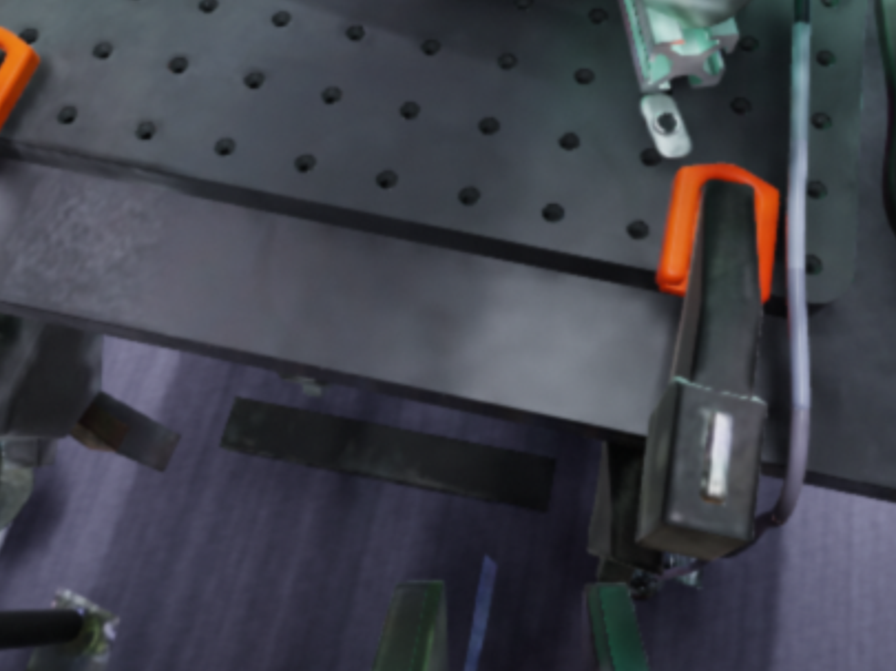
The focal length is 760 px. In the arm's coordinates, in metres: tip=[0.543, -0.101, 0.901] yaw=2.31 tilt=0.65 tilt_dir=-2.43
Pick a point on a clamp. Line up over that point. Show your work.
Clamp: pixel (715, 218)
Going straight down, the gripper lands at: (507, 603)
Error right in the picture ≈ 0.053 m
Error up in the picture ≈ 0.100 m
Picture right, in the arm's axes = (cos(yaw), sin(yaw)) = (cos(2.31), sin(2.31)) = (-0.674, 0.739)
Picture up, in the arm's axes = (-sin(yaw), cos(yaw)) = (-0.739, -0.674)
Move = error right * picture right + error up * picture up = 0.053 * (-0.674, 0.739) + 0.100 * (-0.739, -0.674) = (-0.110, -0.028) m
Goal = tip + move = (0.543, -0.101) + (-0.110, -0.028) = (0.433, -0.129) m
Distance to move = sqrt((-0.110)^2 + (-0.028)^2) = 0.114 m
Already lined up (within 0.02 m)? 0.114 >= 0.02, so no
